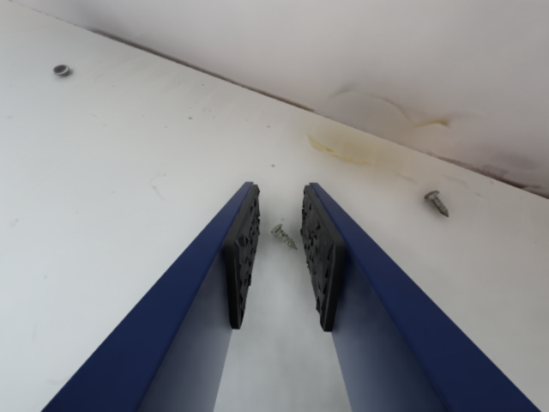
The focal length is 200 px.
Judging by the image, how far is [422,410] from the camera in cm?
1.9

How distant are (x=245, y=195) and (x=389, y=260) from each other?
0.157 feet

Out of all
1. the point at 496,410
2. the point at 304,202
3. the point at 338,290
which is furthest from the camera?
the point at 304,202

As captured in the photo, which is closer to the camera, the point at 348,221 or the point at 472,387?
the point at 472,387

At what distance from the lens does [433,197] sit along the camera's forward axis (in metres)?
0.100

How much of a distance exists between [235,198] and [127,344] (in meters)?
0.048

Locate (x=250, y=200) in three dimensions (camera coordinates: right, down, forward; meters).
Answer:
(-0.008, -0.002, 0.066)

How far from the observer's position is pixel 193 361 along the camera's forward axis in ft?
0.087

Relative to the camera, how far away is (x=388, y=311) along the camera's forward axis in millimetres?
25

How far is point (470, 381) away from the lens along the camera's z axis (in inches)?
0.69

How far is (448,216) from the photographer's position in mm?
99

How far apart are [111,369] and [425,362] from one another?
0.096 ft

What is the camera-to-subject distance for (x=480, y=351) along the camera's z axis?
0.020 m

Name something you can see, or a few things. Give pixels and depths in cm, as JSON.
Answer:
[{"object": "small screw", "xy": [288, 241], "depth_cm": 9.1}]

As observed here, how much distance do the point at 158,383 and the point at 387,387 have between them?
0.086 feet

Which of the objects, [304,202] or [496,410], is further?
[304,202]

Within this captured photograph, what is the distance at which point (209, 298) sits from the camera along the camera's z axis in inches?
1.28

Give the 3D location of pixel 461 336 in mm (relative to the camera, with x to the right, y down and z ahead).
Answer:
(20, 14, 21)
